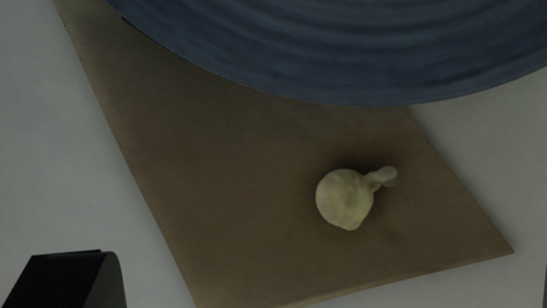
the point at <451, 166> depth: 0.301 m
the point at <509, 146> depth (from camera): 0.296 m
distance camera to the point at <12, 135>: 0.296 m
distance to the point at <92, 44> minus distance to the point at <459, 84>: 0.052 m
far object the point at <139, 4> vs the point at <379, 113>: the point at <379, 113>
